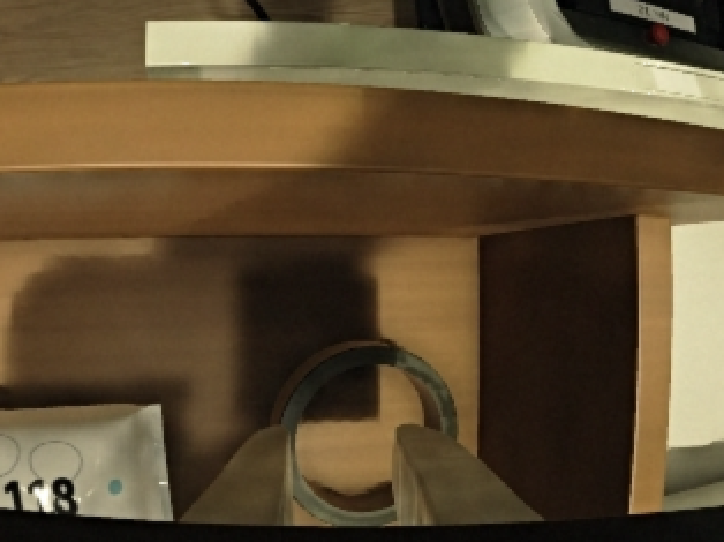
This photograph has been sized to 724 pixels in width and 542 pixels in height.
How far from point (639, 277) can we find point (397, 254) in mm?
100

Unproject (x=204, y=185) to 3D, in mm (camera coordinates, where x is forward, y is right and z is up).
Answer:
(111, -26, 14)

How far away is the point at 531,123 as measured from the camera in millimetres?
108

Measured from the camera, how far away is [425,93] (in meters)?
0.103

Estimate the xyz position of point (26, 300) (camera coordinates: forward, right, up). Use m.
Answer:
(0.209, -0.111, -0.009)

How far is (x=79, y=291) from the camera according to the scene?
21.4 cm

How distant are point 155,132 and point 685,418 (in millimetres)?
567

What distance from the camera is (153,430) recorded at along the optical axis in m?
0.198

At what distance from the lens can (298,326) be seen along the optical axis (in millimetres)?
234

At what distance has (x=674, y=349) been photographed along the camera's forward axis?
1.772 feet

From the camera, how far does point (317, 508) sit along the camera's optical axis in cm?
21.6

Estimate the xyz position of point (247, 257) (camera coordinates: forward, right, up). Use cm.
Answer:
(23.0, -3.8, 0.5)

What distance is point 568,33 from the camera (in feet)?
2.152

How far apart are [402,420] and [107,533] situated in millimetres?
186

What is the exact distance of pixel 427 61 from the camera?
0.267m

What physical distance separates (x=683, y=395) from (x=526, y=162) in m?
0.517

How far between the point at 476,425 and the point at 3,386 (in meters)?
0.170
